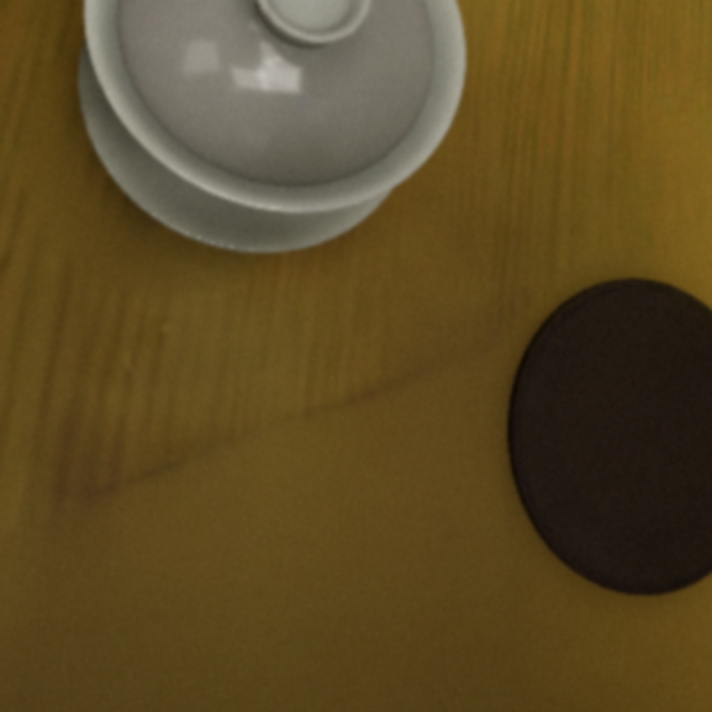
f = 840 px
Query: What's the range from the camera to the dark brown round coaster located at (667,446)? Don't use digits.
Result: two hundred seventy-two millimetres
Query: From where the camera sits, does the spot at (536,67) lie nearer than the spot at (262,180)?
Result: no
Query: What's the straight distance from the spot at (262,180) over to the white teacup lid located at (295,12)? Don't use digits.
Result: thirty-eight millimetres
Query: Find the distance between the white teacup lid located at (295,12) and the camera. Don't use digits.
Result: one hundred seventy millimetres
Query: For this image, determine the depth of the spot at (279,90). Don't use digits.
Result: one hundred seventy-seven millimetres
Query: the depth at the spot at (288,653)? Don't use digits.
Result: two hundred forty-two millimetres
